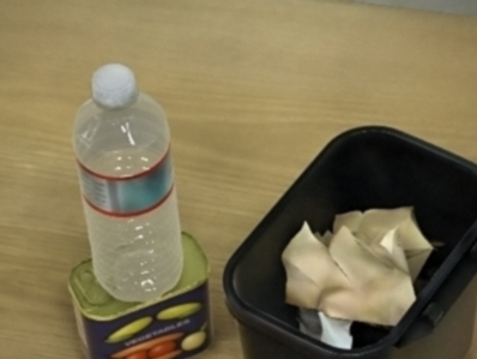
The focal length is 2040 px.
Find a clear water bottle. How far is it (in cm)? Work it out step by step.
Pixel: (121, 174)
Endpoints: (82, 201), (175, 190)
Span in pixels = √((175 - 82)² + (201 - 190)²) = 94 px
Physical span ≈ 6.3 cm
Depth = focal length · physical span / span in pixels = 2040 · 6.3 / 94 = 136.7 cm
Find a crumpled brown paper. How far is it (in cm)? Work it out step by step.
Pixel: (349, 259)
Endpoints: (286, 272), (424, 264)
Span in pixels = √((424 - 286)² + (272 - 264)²) = 138 px
Physical span ≈ 9.8 cm
Depth = focal length · physical span / span in pixels = 2040 · 9.8 / 138 = 144.9 cm
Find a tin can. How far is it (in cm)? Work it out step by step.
Pixel: (149, 331)
Endpoints: (77, 328), (209, 290)
Span in pixels = √((209 - 77)² + (328 - 290)²) = 137 px
Physical span ≈ 9.8 cm
Depth = focal length · physical span / span in pixels = 2040 · 9.8 / 137 = 145.9 cm
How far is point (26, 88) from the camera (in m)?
1.687
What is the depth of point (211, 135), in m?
1.641
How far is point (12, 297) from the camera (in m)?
1.541
